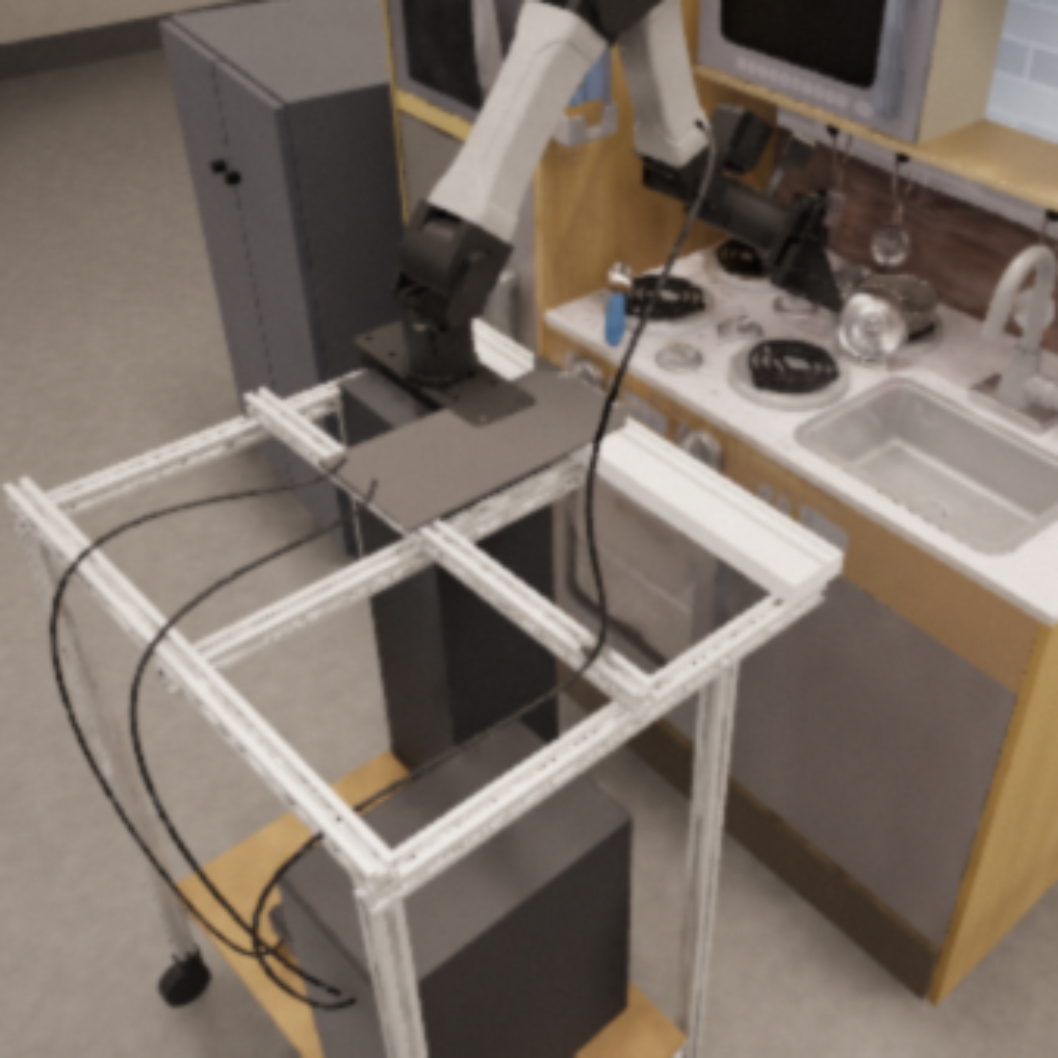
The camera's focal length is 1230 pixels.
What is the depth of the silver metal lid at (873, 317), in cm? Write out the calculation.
Physical size ≈ 8.6 cm
Edge pixels: (852, 361), (888, 290)
Apparent size = √((888 − 852)² + (361 − 290)²) = 80 px
Depth = focal length × physical size / apparent size = 1230 × 8.6 / 80 = 132.2 cm
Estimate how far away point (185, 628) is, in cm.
186.4
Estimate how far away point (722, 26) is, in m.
1.360
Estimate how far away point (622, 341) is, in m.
1.381
